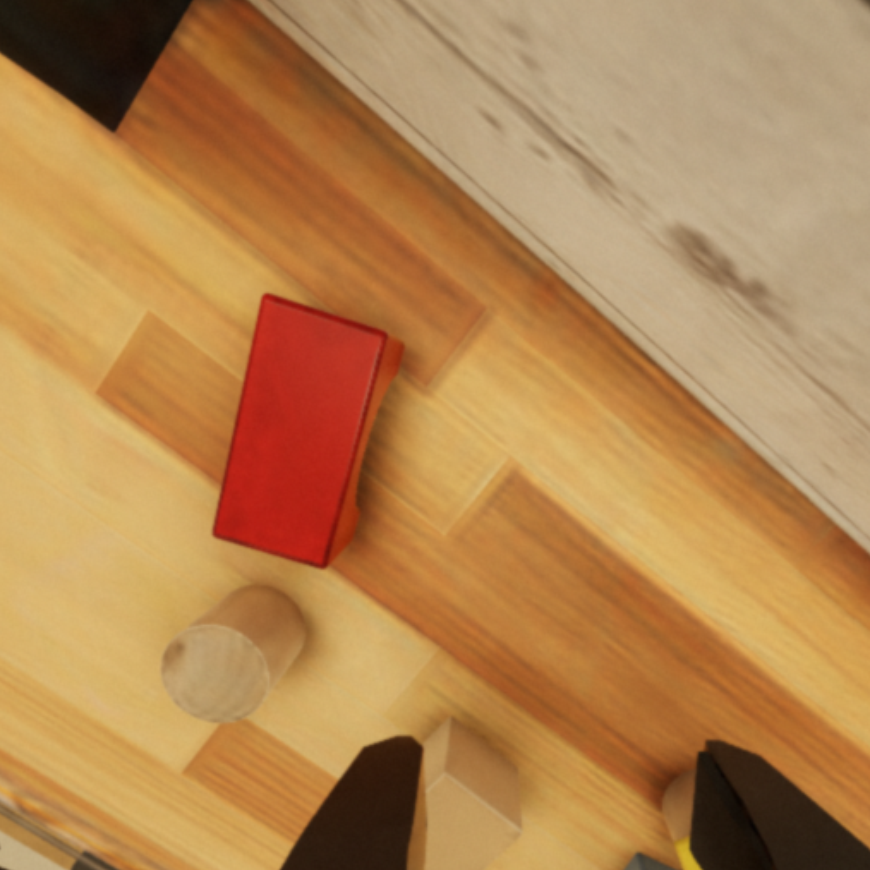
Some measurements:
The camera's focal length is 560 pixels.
how wide the red arch block near (x=320, y=407) is in cm?
Answer: 3.0 cm
how wide the cylinder near (x=251, y=637) is in cm?
Answer: 2.8 cm
What length does the red arch block near (x=320, y=407) have in cm?
Answer: 6.0 cm
Depth reading at the red arch block near (x=320, y=407) in cm?
Answer: 13.1 cm
